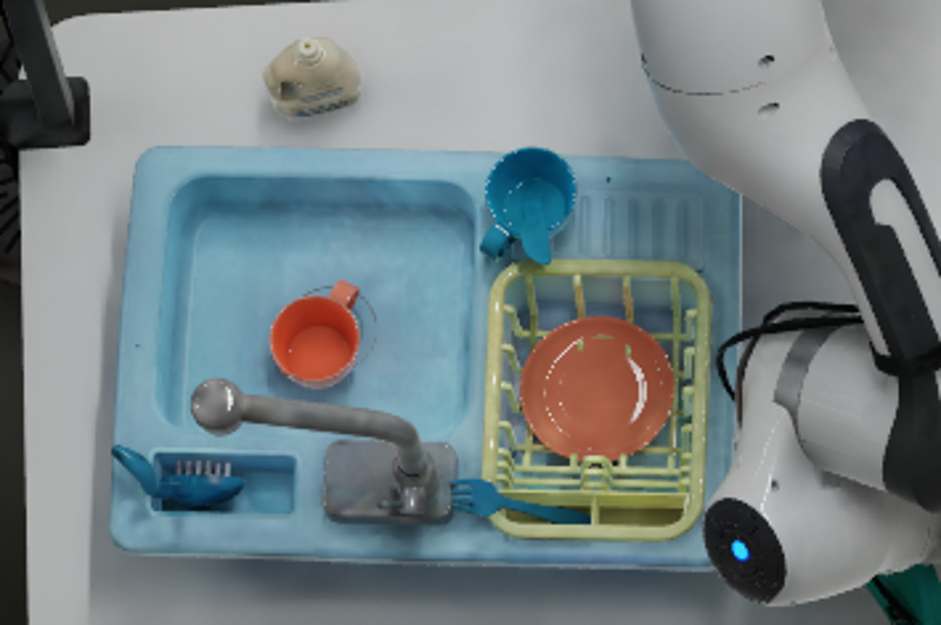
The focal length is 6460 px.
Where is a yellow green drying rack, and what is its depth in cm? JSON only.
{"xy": [640, 515], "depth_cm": 409.3}
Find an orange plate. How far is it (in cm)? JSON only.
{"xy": [568, 401], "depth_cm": 412.6}
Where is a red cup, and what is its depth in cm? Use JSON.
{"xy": [306, 345], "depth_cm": 415.1}
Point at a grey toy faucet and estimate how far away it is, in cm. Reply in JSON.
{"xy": [396, 454], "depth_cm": 396.6}
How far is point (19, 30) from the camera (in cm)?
403.8
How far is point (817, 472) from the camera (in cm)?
390.5
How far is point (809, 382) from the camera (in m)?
3.87
